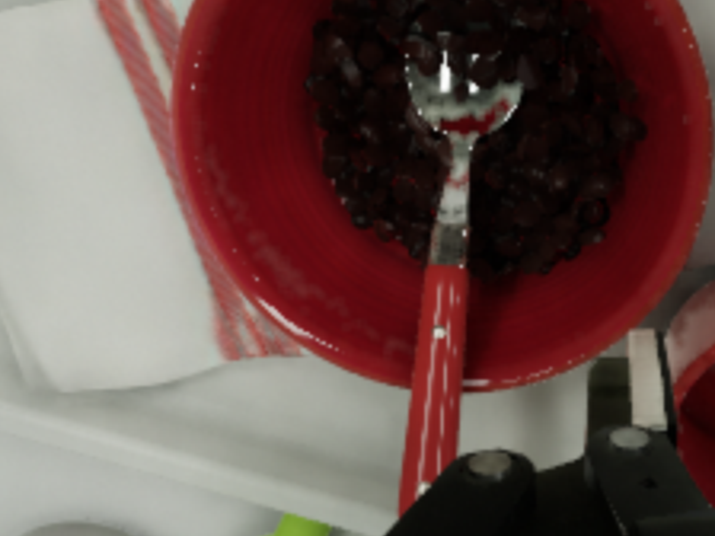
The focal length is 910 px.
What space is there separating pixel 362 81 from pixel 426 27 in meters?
0.033

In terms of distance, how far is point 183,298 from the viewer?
14.87 inches

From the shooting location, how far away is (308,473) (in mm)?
379

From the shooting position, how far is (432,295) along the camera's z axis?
0.973 ft

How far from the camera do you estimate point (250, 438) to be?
392 millimetres

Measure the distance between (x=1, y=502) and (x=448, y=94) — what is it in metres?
0.278

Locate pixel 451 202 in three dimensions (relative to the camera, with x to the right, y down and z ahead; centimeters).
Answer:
(3.2, -2.2, 30.5)

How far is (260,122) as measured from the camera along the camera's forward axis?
32.0cm

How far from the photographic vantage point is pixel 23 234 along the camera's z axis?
37.5 centimetres

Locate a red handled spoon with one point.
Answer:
(432,381)

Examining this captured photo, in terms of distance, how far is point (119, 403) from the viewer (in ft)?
1.316

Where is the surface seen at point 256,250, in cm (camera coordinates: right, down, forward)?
(-2.9, -0.6, 31.5)

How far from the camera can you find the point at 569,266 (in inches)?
12.51

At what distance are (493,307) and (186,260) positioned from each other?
0.396 feet
